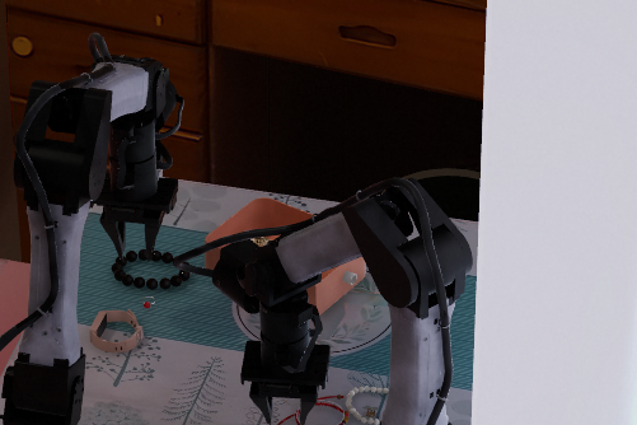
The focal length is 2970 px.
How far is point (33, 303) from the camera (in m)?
3.413
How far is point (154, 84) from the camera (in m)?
3.581
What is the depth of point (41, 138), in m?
3.365
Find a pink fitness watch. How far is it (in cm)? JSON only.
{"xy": [132, 341], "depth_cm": 373.8}
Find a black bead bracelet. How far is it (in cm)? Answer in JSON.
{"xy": [125, 280], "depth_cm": 384.6}
